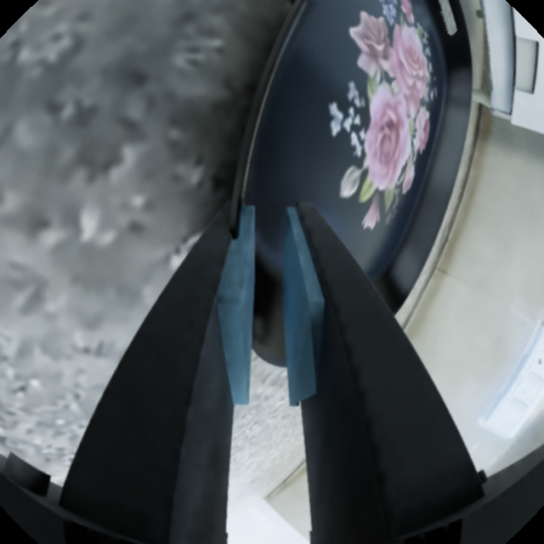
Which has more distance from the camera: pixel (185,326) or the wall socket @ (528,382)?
My answer is the wall socket @ (528,382).
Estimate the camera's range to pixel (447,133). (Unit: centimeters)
The camera is 15.9 cm from pixel (447,133).
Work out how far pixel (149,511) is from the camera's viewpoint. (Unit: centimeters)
It's about 0.9 cm away.
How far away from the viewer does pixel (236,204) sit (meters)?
I'd estimate 0.040 m.
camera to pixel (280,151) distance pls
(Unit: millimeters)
Roughly 70 mm from the viewpoint.
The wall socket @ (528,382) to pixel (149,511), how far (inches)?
22.3 in
